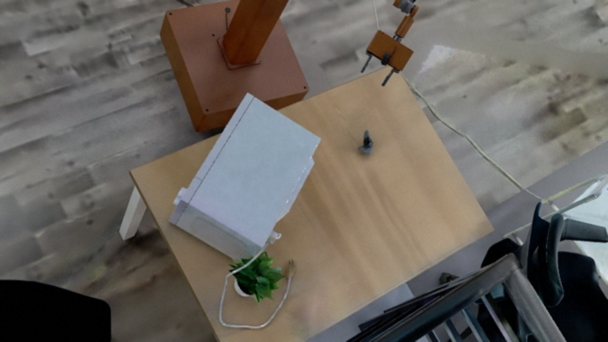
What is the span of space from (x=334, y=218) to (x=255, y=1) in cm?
97.2

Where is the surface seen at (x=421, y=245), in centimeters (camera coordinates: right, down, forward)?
(46.2, 29.4, 270.7)

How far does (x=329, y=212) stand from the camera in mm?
2624

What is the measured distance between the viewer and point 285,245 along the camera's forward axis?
8.258 ft

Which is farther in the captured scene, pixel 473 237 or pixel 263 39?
pixel 263 39

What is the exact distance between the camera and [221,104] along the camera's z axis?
10.514ft

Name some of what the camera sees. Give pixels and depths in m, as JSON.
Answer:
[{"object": "white microwave", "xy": [251, 170], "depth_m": 2.283}, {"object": "potted plant", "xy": [253, 275], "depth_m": 2.285}, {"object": "power cord", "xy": [289, 271], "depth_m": 2.462}]

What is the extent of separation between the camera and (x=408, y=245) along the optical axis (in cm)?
268.9

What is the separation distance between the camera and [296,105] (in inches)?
107.89

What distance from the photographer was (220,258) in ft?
7.938

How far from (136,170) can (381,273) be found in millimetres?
984

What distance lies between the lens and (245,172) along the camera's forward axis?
7.458ft

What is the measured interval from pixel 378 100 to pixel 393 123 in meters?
0.113

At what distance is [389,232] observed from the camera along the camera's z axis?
8.796 ft

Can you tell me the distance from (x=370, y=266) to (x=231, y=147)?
0.731 m

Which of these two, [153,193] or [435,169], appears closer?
[153,193]

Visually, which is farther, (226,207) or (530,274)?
(530,274)

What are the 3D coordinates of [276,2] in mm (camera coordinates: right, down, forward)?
(-113, -698, 2859)
